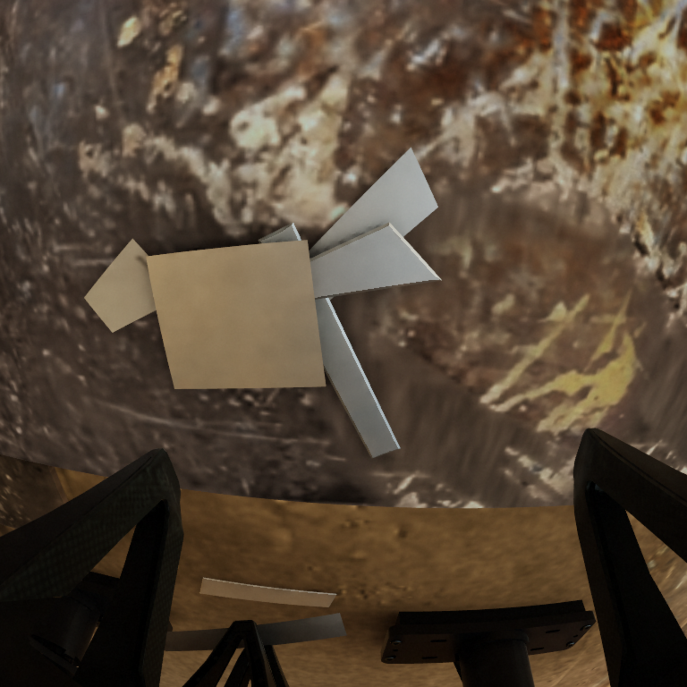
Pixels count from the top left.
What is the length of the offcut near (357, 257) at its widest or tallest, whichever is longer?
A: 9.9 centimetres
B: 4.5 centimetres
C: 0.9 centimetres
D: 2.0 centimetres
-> B
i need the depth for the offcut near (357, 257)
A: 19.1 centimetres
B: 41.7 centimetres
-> A
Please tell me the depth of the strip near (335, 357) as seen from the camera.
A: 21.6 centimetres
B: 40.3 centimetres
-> A
